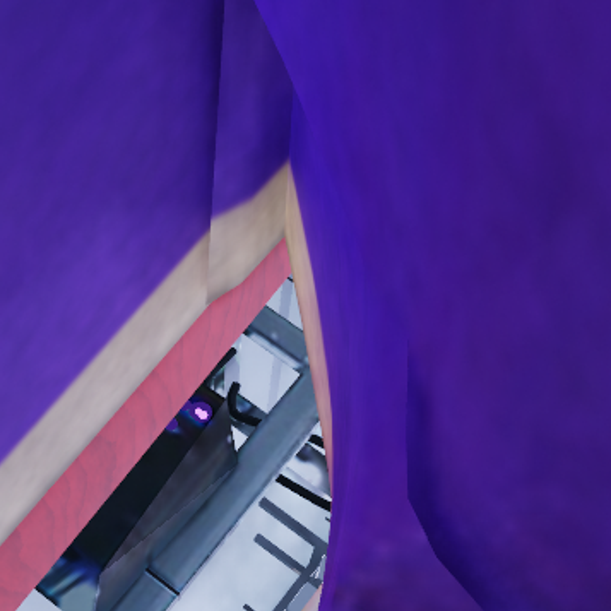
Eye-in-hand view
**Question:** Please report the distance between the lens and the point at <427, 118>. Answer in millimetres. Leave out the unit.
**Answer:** 81

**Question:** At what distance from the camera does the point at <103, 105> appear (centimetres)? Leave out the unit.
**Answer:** 11.7

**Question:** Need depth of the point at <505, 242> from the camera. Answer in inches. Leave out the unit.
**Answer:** 2.9

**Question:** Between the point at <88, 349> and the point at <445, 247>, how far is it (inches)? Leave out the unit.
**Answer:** 3.1

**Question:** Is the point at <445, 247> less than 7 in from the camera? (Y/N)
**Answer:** Y.

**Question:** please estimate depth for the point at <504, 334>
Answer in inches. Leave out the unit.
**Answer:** 3.0

